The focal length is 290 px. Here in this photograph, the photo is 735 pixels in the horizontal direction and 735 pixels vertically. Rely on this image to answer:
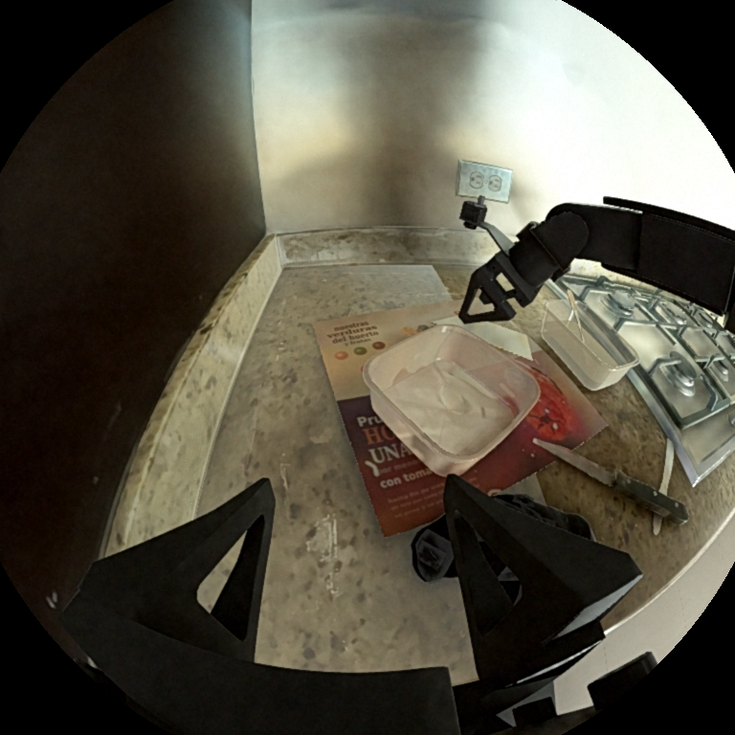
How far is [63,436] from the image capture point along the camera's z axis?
0.303ft

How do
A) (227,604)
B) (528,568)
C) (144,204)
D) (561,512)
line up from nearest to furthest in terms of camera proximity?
(528,568), (227,604), (144,204), (561,512)

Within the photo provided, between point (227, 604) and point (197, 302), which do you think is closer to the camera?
point (227, 604)

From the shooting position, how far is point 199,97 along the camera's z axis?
0.577 ft

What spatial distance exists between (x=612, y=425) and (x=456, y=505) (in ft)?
1.027

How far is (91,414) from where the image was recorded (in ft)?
0.388

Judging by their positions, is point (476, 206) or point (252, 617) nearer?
point (252, 617)

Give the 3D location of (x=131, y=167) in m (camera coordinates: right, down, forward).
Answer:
(-0.180, -0.152, 0.127)

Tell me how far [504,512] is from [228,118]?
485 mm

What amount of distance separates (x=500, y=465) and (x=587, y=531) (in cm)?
10.4

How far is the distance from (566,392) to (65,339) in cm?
46.3

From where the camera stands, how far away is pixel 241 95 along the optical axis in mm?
269

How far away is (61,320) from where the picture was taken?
94 mm

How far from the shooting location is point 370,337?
0.371 m

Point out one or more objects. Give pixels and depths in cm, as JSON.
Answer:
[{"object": "hob pan grate", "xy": [660, 362], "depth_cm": 26.5}, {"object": "wall socket plate", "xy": [469, 187], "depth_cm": 44.7}, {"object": "black-handled knife", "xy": [643, 496], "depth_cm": 16.9}]

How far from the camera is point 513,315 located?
0.948ft

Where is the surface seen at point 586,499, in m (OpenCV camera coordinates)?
(0.208, 0.125, 0.196)

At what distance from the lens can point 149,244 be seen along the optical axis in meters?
0.173
